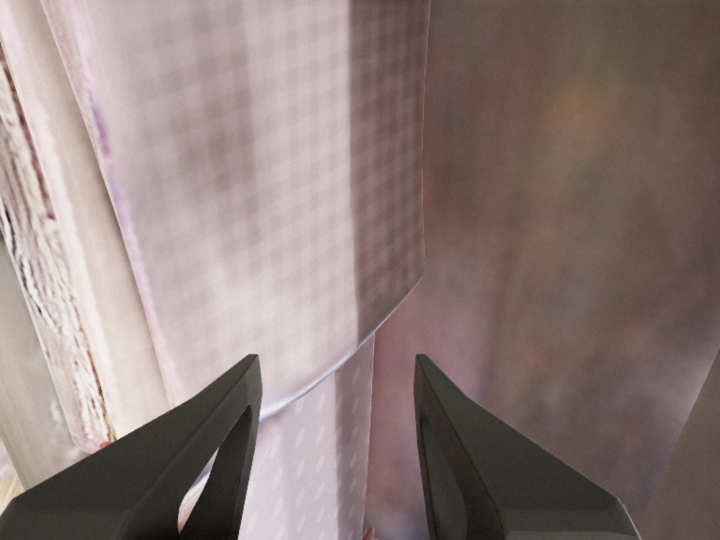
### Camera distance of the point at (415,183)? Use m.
0.410 m

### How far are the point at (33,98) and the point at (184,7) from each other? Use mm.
64 mm

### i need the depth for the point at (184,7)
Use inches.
7.3 in

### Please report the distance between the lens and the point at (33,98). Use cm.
18.3 cm

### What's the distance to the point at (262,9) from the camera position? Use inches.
8.9 in

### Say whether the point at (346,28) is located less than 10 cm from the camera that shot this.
No

